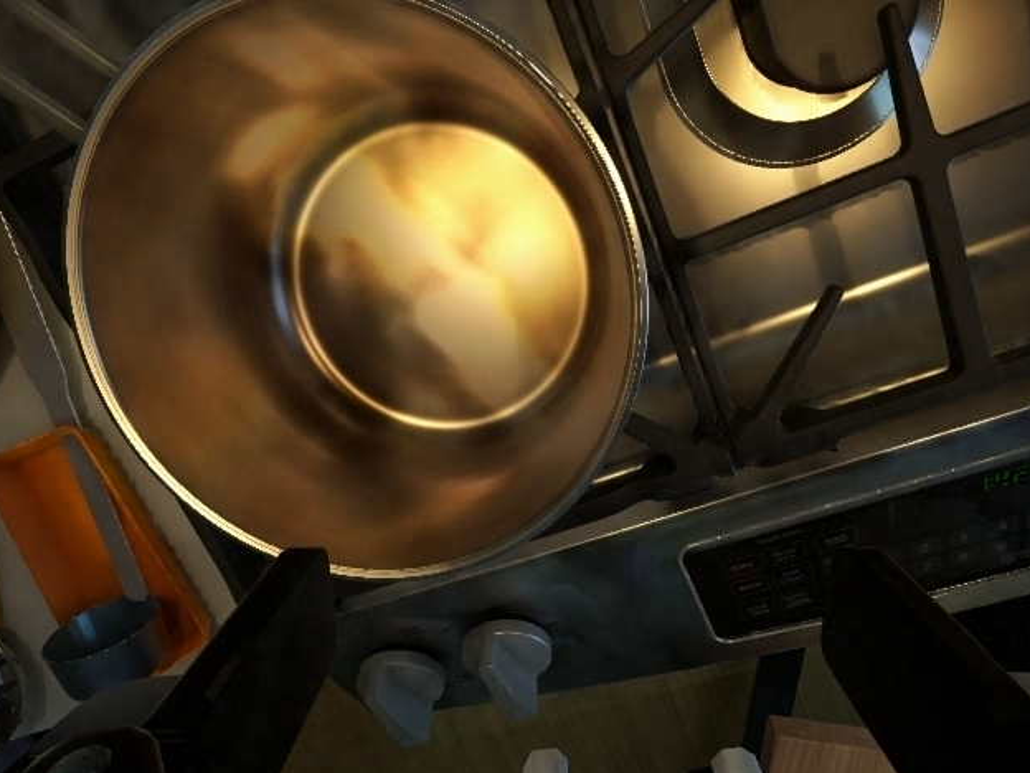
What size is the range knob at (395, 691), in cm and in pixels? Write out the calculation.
True size: about 5.0 cm
Edges: (356, 679), (433, 703)
Apparent size = sqrt((433 - 356)^2 + (703 - 679)^2) = 81 px
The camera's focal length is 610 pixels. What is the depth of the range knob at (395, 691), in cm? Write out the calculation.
Distance = focal length * true size / apparent size = 610 * 5.0 / 81 = 37.7 cm
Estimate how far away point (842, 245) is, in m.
0.322
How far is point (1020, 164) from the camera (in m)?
0.302
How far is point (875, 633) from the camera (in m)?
0.087
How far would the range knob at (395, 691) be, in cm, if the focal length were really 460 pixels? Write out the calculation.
Distance = focal length * true size / apparent size = 460 * 5.0 / 81 = 28.4 cm
